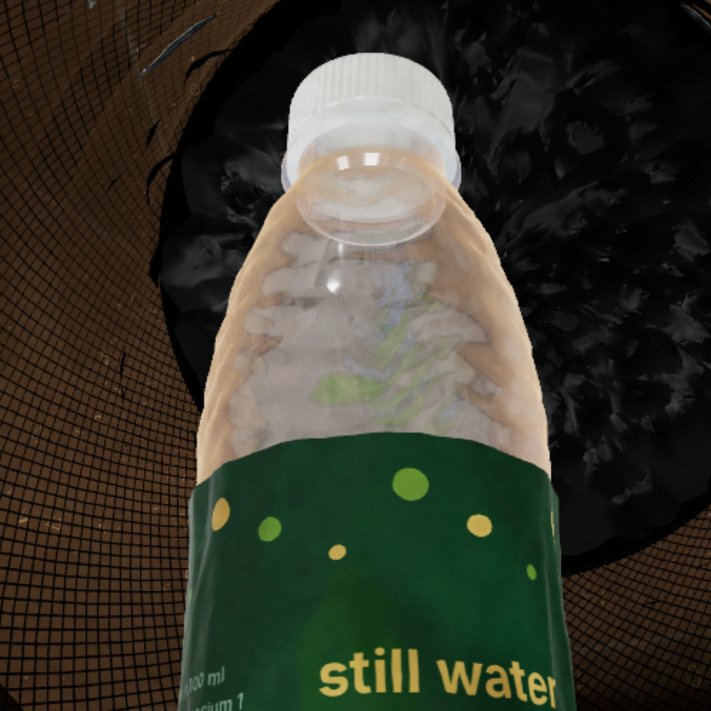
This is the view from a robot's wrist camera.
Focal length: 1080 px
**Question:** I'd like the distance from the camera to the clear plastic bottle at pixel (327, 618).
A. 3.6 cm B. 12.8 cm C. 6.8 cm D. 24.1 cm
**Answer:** B

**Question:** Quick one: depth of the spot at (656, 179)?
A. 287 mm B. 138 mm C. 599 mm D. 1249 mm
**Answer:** A

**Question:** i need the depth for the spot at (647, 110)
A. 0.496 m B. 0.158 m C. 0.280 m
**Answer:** C

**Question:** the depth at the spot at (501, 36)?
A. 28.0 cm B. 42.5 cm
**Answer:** A

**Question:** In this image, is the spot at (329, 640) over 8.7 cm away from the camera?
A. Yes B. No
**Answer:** A

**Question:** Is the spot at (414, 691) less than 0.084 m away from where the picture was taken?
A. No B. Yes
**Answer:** A

